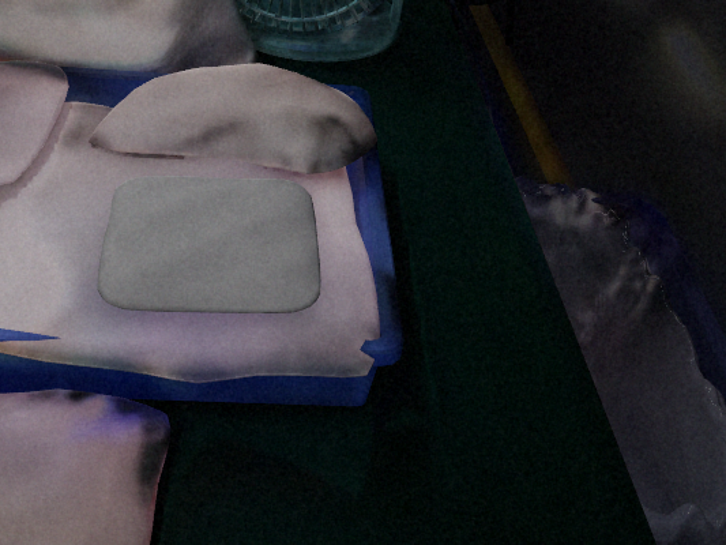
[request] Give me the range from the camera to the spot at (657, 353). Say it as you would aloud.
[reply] One thousand six millimetres.
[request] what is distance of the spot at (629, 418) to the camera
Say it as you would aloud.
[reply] One thousand thirty-eight millimetres.
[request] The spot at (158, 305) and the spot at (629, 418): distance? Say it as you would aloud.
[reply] Seven hundred eighty-six millimetres.
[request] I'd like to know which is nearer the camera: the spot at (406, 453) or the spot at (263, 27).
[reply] The spot at (406, 453).
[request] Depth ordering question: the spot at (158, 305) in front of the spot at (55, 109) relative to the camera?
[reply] Yes.
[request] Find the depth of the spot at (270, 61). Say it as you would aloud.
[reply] Six hundred twenty-six millimetres.
